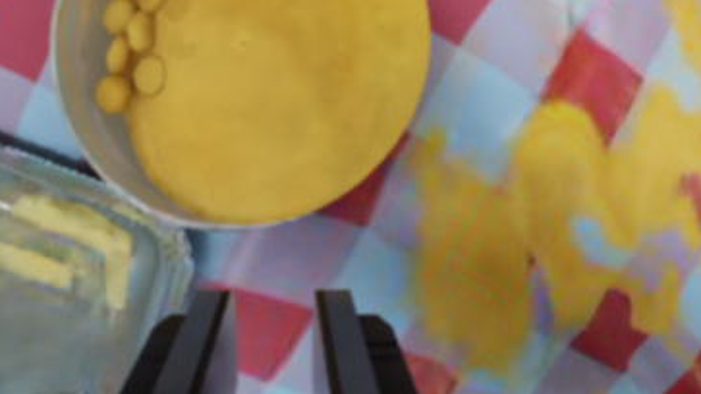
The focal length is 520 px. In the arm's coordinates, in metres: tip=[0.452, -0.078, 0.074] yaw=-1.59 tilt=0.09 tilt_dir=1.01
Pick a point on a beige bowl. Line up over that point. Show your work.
Beige bowl: at (74, 78)
Where the gripper would land: (306, 203)
Error right in the image ≈ -0.075 m
Error up in the image ≈ 0.055 m
Image right, in the arm's axes = (cos(yaw), sin(yaw)) = (cos(-1.59), sin(-1.59)) = (-0.019, -1.000)
Image up, in the arm's axes = (-sin(yaw), cos(yaw)) = (1.000, -0.019)
Move = error right · image right + error up · image up = -0.075 · (-0.019, -1.000) + 0.055 · (1.000, -0.019) = (0.056, 0.074) m
Target = tip + move = (0.452, -0.078) + (0.056, 0.074) = (0.508, -0.004) m
Length of the move = √(0.056² + 0.074²) = 0.093 m
Lined up to begin with (within 0.02 m)? 0.093 ≥ 0.02, so no
